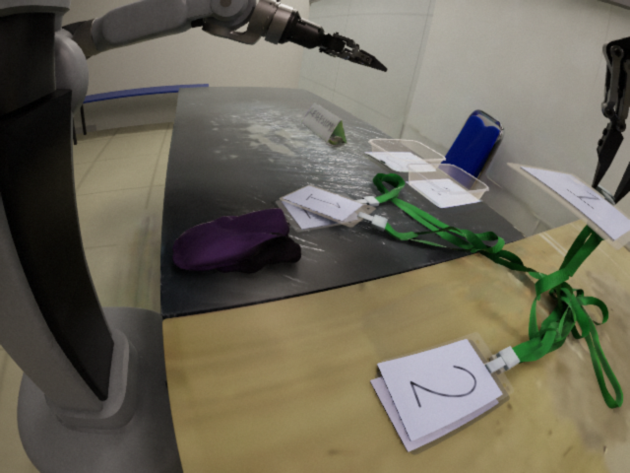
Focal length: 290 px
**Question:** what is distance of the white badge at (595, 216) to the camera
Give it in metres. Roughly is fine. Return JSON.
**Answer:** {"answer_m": 0.10}

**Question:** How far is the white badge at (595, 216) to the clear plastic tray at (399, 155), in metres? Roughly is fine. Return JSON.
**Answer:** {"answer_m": 0.61}

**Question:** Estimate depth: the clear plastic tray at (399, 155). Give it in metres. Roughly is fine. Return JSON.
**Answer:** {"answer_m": 0.67}

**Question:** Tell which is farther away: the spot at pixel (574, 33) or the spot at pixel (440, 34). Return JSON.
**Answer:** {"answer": "spot at pixel (440, 34)"}

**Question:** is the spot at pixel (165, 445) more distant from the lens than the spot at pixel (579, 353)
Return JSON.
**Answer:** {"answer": true}

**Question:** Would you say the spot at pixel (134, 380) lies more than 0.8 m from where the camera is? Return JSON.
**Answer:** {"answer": false}

